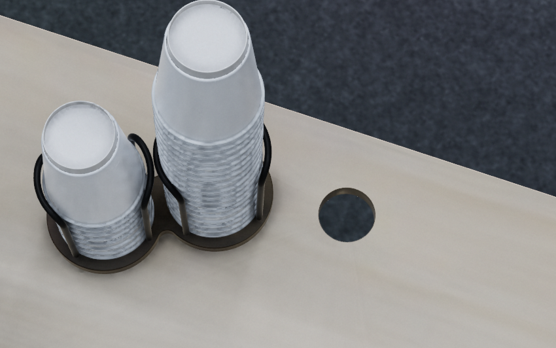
The camera is separated from the dark brown double cup holder at (263, 207) by one hundred sixty-five centimetres.
The camera is separated from the spot at pixel (458, 167) by one hundred sixty-seven centimetres.
The camera is separated from the spot at pixel (231, 205) by one hundred fifty-seven centimetres.
The camera is separated from the spot at pixel (152, 335) by one hundred sixty-three centimetres.
The camera is separated from the spot at pixel (186, 190) by one hundred fifty-three centimetres.
